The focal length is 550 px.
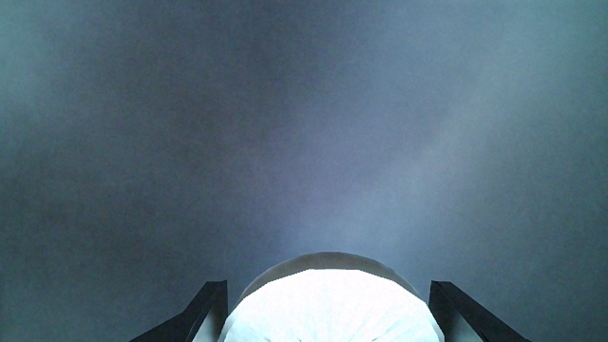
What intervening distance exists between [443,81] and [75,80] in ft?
0.466

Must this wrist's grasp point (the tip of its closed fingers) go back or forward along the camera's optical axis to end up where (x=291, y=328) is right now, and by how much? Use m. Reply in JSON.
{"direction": "back", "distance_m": 0.026}

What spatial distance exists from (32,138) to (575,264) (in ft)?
0.788

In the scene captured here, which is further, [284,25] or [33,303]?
[33,303]

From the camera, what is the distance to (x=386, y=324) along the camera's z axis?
0.154 m

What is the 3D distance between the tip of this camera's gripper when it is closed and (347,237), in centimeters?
6.5

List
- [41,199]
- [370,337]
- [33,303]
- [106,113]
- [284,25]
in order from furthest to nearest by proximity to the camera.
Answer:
1. [33,303]
2. [41,199]
3. [106,113]
4. [284,25]
5. [370,337]

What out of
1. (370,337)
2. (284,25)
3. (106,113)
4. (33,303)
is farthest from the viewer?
(33,303)

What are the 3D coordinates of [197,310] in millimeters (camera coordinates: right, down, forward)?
(-30, 39, 154)

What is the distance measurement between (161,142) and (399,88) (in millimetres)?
98

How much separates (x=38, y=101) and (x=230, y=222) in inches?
3.65

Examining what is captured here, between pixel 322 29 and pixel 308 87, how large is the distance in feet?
0.075

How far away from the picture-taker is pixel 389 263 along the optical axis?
24.8cm

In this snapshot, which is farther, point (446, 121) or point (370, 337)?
point (446, 121)

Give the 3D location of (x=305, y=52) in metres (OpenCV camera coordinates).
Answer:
(0.001, -0.044, 0.203)

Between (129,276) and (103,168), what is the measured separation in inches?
2.32

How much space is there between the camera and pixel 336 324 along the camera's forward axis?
154mm

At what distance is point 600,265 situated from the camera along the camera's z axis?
0.242 meters

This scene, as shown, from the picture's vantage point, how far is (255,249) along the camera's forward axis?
24.8 cm

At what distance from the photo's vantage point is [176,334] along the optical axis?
138 mm

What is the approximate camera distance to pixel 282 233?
0.798 feet

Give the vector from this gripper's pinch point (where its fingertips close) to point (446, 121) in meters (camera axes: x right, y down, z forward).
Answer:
(0.048, -0.065, 0.033)

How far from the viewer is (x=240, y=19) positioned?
198 millimetres

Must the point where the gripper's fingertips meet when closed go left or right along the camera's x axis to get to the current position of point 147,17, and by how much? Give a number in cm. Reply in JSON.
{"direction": "left", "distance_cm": 6.5}

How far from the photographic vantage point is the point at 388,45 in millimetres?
200

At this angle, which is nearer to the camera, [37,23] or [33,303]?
[37,23]

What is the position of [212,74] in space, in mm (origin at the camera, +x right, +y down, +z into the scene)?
(-35, -37, 209)
